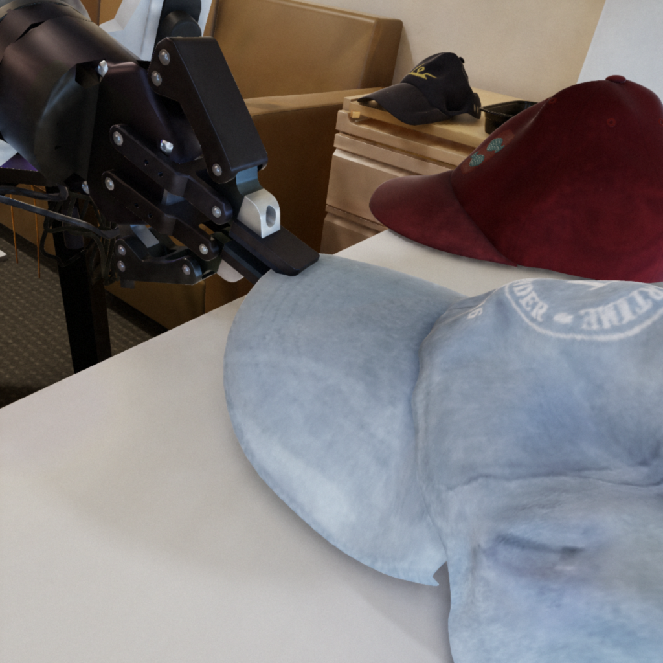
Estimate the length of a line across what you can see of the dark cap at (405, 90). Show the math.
Physical span ~ 20.0 cm
Edge pixels: (365, 95), (469, 84)
Span in pixels = sqrt((469 - 365)**2 + (95 - 84)**2) = 105 px
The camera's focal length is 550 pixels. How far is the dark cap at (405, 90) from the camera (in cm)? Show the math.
Depth = focal length * physical span / span in pixels = 550 * 20.0 / 105 = 104.8 cm
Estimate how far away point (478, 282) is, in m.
0.384
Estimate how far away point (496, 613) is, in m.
0.136
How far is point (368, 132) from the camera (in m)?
1.080
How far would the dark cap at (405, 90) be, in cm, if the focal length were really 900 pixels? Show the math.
Depth = focal length * physical span / span in pixels = 900 * 20.0 / 105 = 171.4 cm
